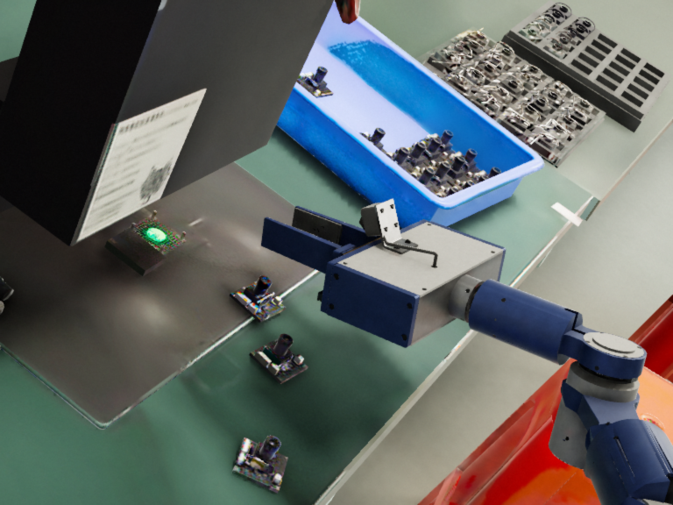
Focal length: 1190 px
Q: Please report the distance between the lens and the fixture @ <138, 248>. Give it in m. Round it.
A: ~1.0 meters.
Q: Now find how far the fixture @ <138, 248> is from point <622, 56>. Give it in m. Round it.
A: ~1.1 meters.
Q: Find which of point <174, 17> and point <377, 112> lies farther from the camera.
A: Point <377, 112>.
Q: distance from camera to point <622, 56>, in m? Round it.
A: ~1.9 meters.
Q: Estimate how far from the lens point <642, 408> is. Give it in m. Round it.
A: ~1.7 meters.
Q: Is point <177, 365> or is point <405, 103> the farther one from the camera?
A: Point <405, 103>.
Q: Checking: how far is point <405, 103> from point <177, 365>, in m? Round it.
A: ~0.6 meters.
